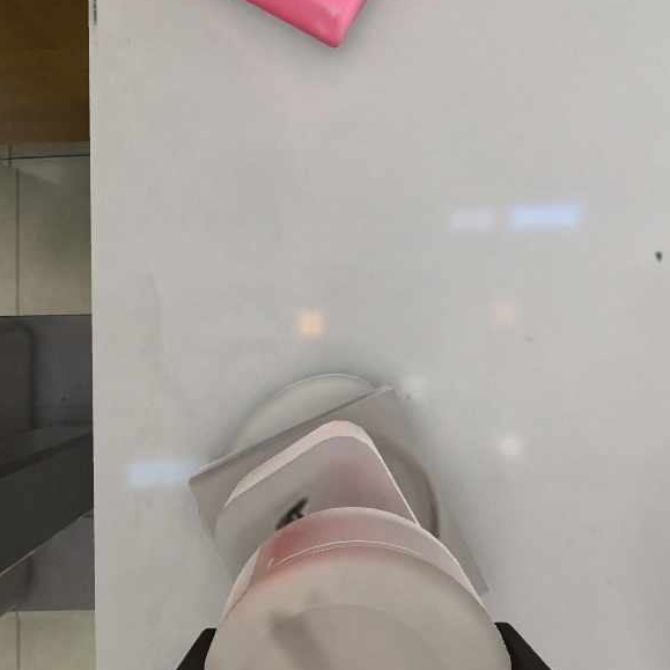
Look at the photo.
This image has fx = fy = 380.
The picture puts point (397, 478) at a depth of 137 mm.
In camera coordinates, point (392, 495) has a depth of 111 mm.
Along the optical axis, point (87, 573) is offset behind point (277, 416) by 504 mm.
